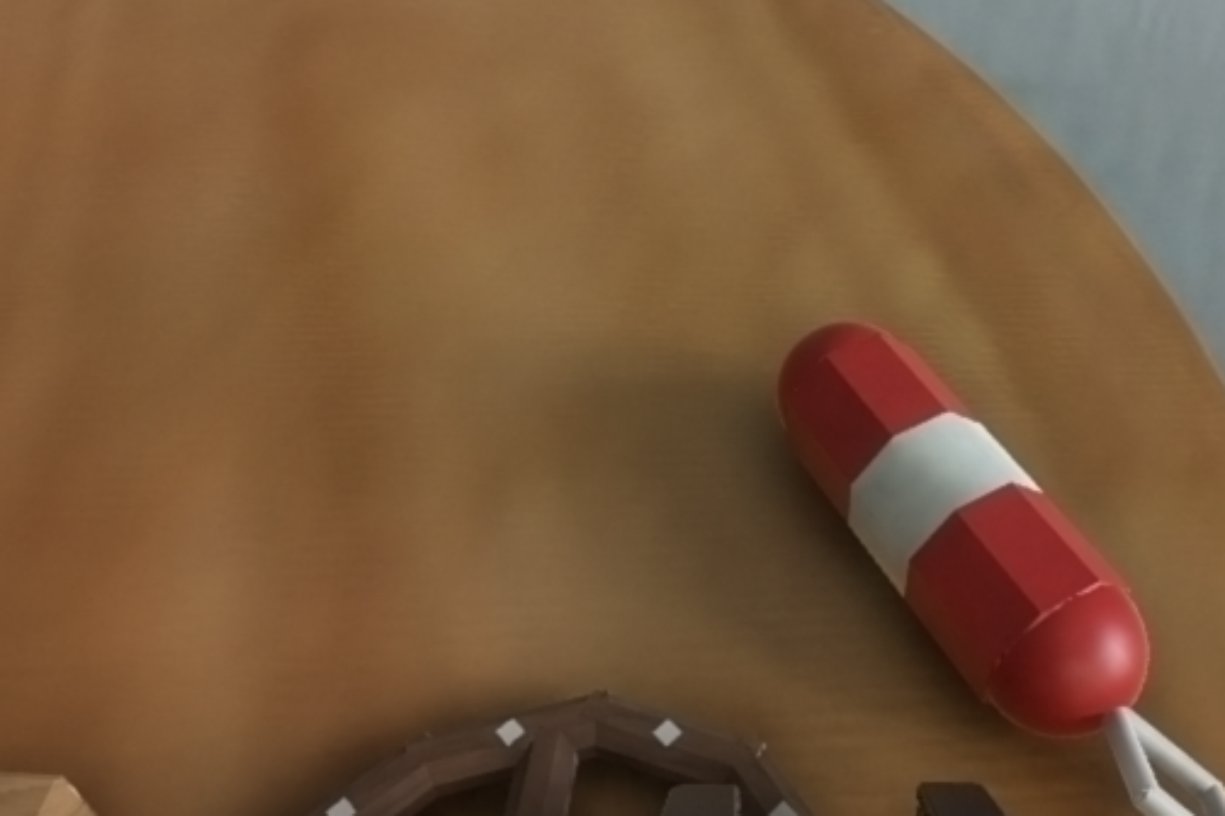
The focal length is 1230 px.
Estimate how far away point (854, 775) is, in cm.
15.6
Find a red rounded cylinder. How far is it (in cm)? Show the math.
Position in the image: (951, 554)
Endpoints: (966, 679), (1100, 557)
Apparent size = sqrt((1100 - 966)^2 + (679 - 557)^2) = 181 px
Real size: about 2.3 cm
Distance from the camera = focal length * real size / apparent size = 1230 * 2.3 / 181 = 15.6 cm
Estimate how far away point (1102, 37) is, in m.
0.465
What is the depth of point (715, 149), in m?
0.250
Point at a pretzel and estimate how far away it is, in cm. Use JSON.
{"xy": [494, 751], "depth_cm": 15.1}
